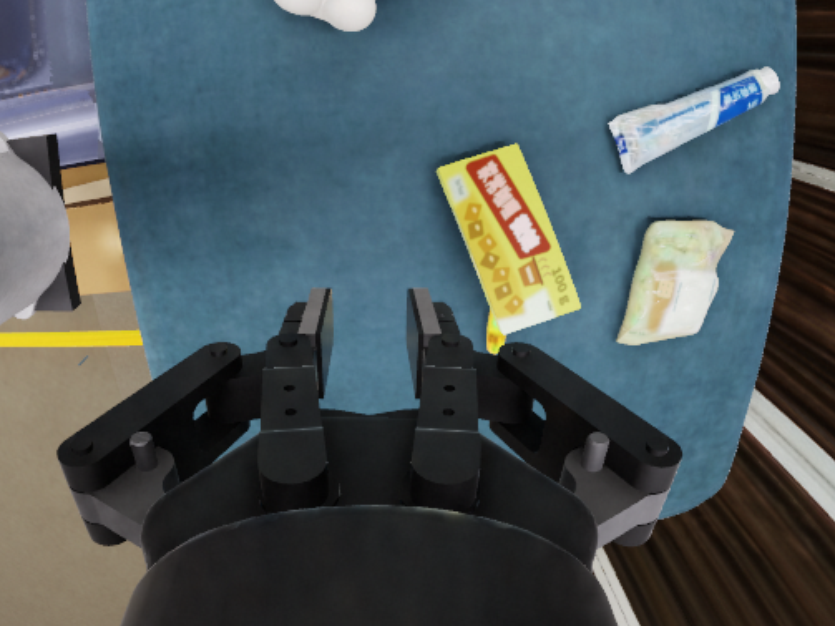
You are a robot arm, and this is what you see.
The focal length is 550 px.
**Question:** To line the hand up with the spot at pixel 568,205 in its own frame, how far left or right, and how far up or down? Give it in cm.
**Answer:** Move 18.3cm to the right and 3.3cm down.

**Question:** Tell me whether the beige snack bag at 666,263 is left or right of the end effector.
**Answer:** I'd say right.

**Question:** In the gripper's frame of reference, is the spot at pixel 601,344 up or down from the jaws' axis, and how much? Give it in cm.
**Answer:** Move 17.9cm down.

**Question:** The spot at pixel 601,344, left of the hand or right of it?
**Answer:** Going by the photo, right.

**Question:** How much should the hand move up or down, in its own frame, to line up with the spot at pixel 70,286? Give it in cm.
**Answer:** Go 10.2cm down.

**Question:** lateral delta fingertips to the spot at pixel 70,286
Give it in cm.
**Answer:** Approximately 28.9cm to the left.

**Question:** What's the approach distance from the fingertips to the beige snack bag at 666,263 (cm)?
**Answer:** The beige snack bag at 666,263 is 27.1cm ahead.

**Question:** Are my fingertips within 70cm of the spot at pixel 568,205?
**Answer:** yes

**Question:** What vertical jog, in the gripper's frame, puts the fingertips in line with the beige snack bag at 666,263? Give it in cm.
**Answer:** It's 7.7cm down.

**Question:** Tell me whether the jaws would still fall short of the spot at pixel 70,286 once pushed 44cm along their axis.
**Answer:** no

